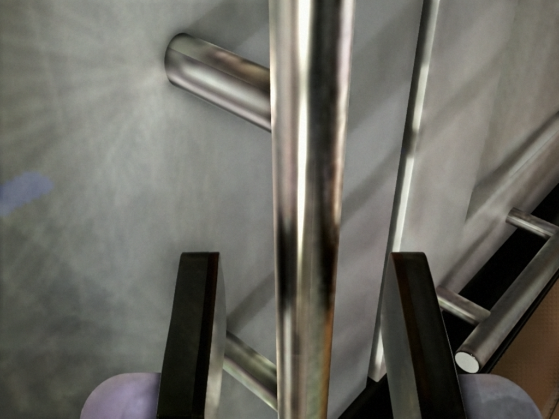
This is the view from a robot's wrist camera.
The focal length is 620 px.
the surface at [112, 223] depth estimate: 0.109 m.
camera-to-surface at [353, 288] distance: 0.209 m.
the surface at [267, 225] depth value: 0.150 m.
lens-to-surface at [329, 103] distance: 0.082 m.
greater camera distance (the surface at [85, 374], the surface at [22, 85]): The surface at [85, 374].
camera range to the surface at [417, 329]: 0.100 m.
